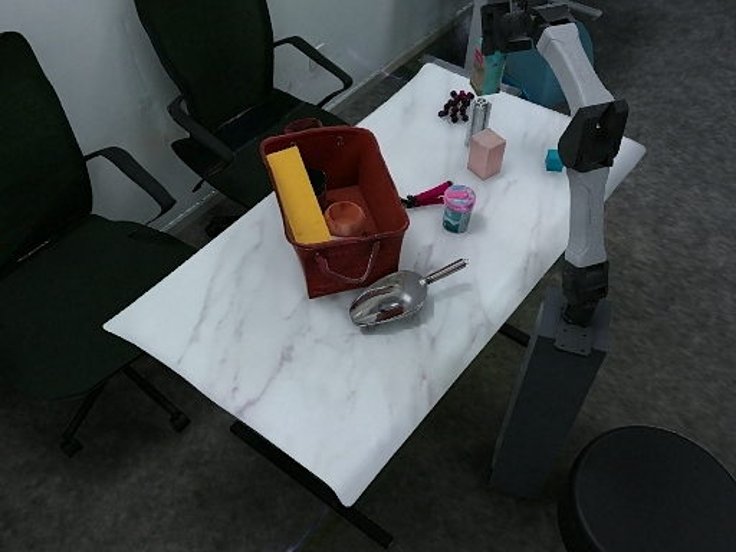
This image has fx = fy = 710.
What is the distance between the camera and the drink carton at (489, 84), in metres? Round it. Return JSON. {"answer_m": 1.6}
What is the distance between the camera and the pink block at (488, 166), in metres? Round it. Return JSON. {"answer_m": 1.7}
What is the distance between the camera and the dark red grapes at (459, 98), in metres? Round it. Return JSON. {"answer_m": 1.9}
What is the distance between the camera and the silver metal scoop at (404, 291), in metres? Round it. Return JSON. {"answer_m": 1.5}
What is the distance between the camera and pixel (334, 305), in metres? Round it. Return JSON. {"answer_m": 1.5}
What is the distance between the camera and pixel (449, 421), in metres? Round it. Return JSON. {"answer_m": 2.1}
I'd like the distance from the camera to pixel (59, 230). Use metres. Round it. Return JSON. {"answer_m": 2.0}
